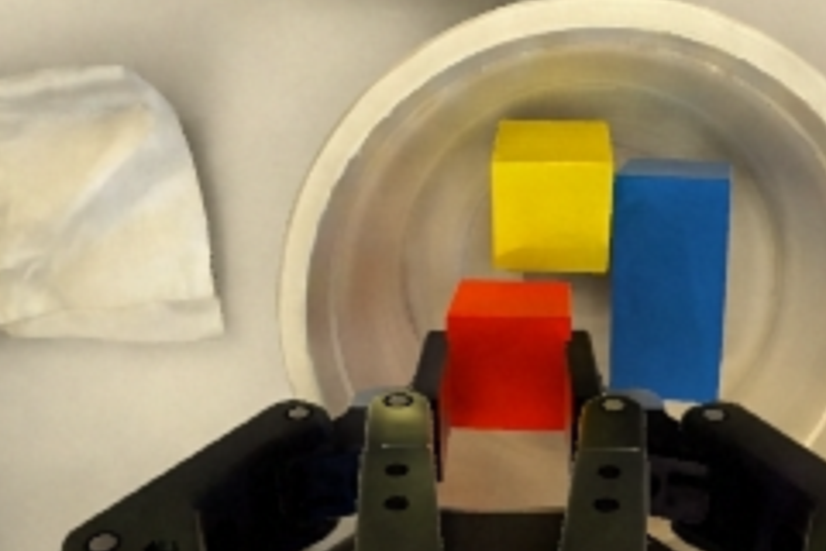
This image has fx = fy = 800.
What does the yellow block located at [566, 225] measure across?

The yellow block located at [566, 225]: about 2.9 cm.

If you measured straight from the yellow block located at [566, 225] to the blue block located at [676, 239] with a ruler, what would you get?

Close to 2.8 cm.

